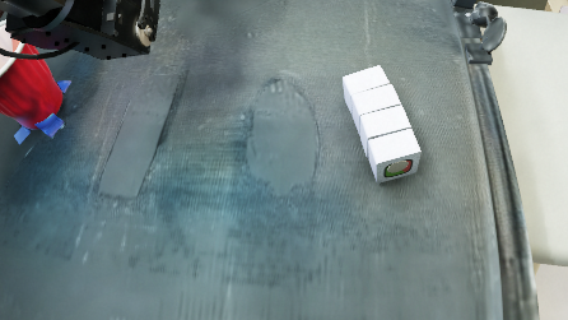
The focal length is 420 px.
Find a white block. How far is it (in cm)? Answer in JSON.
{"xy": [378, 78], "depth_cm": 35.6}
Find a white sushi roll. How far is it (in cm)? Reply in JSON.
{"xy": [377, 121], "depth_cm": 33.4}
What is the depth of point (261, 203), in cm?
35.4
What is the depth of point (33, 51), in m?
0.385
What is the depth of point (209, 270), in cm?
33.0
